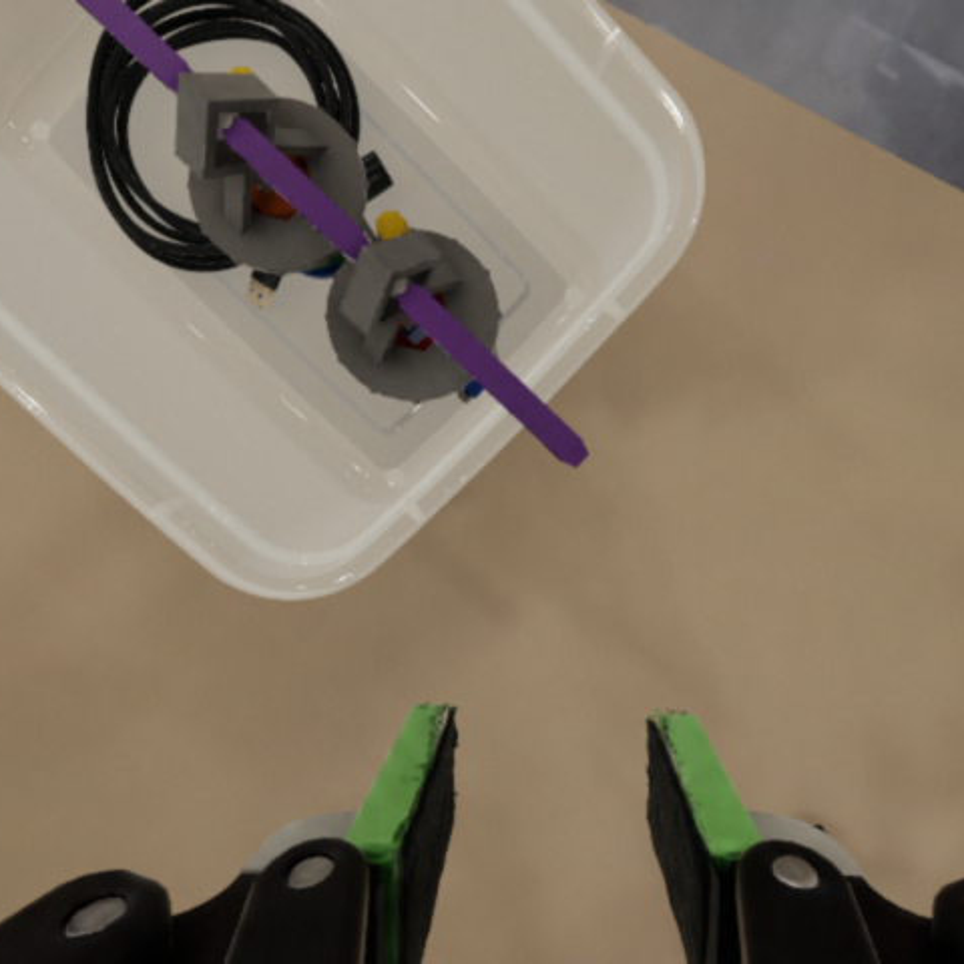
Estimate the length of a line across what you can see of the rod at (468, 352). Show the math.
Real span ≈ 7.6 cm
Edges: (395, 283), (582, 460)
Apparent span = √((582 - 395)² + (460 - 283)²) = 257 px
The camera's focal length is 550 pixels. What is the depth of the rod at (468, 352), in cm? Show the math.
Distance from the camera = focal length × real span / apparent span = 550 × 7.6 / 257 = 16.3 cm
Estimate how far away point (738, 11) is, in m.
1.129
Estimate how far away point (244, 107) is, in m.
0.164
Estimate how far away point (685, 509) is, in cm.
29.5
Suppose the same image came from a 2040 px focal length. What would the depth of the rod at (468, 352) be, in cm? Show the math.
Distance from the camera = focal length × real span / apparent span = 2040 × 7.6 / 257 = 60.3 cm
